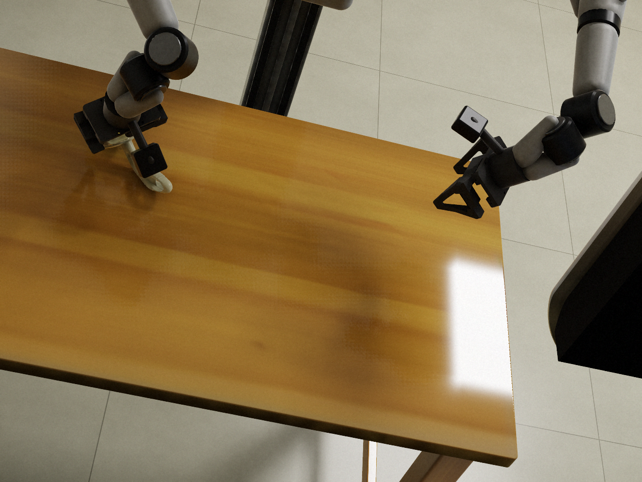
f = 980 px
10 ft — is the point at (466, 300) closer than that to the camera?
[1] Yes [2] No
[1] Yes

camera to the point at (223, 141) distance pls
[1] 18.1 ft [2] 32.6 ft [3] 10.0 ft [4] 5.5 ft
[4] 5.5 ft

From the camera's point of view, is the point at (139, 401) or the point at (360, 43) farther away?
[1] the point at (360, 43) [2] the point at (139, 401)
[1] the point at (360, 43)

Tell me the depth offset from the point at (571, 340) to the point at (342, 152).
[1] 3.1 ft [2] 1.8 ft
[2] 1.8 ft

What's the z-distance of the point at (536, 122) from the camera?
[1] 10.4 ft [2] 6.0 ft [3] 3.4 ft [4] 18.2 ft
[1] 10.4 ft

